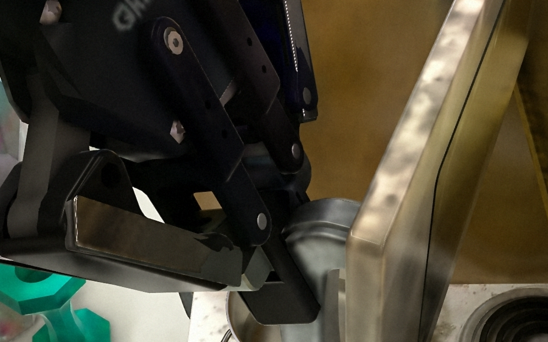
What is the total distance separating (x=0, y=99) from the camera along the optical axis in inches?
56.15

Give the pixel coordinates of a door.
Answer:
(470, 86)

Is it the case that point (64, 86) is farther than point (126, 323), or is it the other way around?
point (126, 323)

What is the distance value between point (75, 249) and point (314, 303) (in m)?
0.099

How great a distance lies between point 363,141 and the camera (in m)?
0.556

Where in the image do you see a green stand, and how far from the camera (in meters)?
[20, 289], 1.144 meters

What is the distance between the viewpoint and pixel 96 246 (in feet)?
0.533

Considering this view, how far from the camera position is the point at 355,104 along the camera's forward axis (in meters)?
0.533

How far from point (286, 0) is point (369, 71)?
0.281 meters

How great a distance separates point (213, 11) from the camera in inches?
7.90

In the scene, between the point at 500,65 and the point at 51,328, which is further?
the point at 51,328

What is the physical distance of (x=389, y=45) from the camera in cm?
49.9

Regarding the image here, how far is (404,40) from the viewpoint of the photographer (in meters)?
0.496

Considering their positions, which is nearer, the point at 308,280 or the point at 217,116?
the point at 217,116

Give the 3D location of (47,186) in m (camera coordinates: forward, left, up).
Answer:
(0.166, 0.047, -0.003)

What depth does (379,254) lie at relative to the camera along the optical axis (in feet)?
0.584

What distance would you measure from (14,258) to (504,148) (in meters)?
0.440

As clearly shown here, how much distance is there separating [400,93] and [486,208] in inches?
5.17

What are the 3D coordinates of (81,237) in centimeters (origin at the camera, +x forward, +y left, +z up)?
(15.9, 3.8, -1.3)
